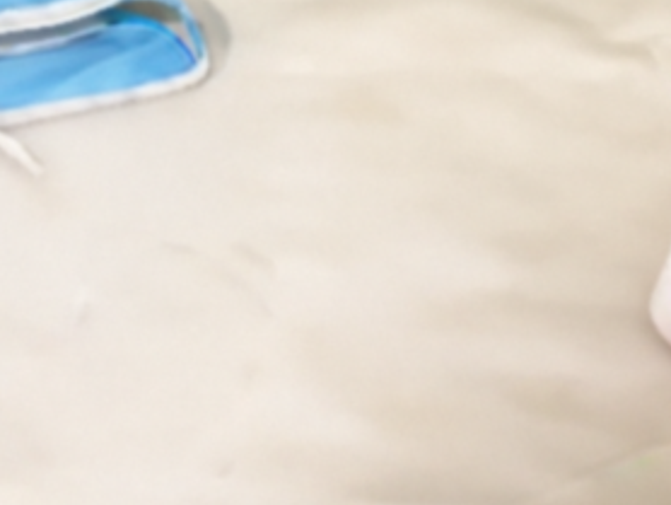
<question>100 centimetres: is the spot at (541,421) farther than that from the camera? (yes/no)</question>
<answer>no</answer>
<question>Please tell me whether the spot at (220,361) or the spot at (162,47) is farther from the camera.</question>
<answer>the spot at (162,47)</answer>
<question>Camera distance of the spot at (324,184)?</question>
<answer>about 51.3 centimetres</answer>
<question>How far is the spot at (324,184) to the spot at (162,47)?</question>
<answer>about 9.6 centimetres</answer>
